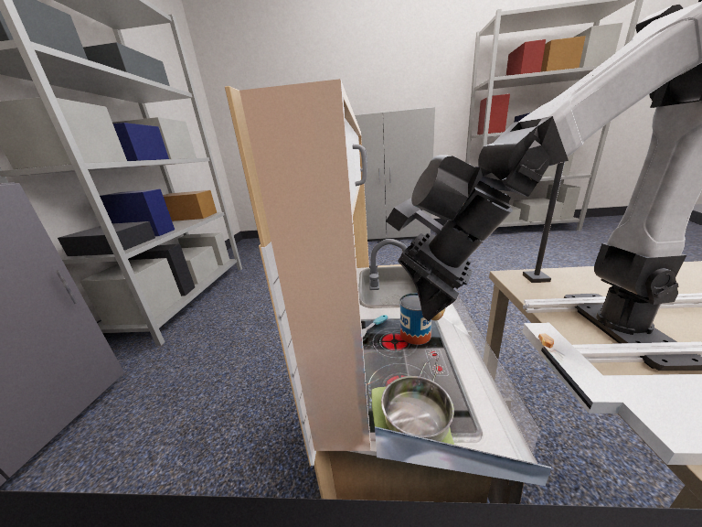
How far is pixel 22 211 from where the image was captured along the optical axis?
0.89 meters

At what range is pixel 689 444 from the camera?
27.3 cm

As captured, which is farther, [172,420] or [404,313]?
[172,420]

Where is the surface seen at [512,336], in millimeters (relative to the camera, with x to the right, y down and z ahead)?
(798, 360, 1297)

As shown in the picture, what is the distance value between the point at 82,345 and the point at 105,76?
1.29m

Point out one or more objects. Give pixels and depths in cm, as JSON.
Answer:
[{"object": "silver metal pot", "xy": [418, 403], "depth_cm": 40.3}]

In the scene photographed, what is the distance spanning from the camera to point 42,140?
1.11 m

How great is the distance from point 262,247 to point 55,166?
1.52 meters

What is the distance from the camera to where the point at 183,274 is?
174.0 centimetres

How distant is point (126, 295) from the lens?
1395 millimetres

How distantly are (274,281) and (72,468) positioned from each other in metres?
1.27

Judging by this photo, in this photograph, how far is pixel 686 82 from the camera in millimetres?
320

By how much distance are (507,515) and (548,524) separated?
0.064ft

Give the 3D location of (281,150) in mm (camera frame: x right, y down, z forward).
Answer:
(-57, -91, 212)

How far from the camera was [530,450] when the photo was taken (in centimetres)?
33.7

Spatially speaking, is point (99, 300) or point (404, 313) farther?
point (99, 300)

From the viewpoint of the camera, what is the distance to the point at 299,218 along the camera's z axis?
234 millimetres

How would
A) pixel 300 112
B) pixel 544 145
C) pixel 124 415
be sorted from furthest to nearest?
1. pixel 124 415
2. pixel 544 145
3. pixel 300 112
